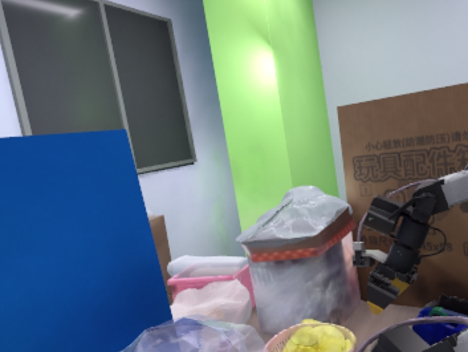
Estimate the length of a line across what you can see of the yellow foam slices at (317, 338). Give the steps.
Real size ≈ 11.3 cm
Endpoints: (290, 338), (338, 338)
Size in pixels = 338 - 290 = 48 px
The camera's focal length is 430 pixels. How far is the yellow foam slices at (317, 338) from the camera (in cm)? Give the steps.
Depth = focal length × real size / size in pixels = 430 × 11.3 / 48 = 101.2 cm
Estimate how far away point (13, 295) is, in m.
0.642
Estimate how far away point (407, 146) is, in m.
1.185
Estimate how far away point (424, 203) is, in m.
0.824
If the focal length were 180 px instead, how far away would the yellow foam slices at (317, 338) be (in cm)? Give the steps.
Depth = focal length × real size / size in pixels = 180 × 11.3 / 48 = 42.4 cm
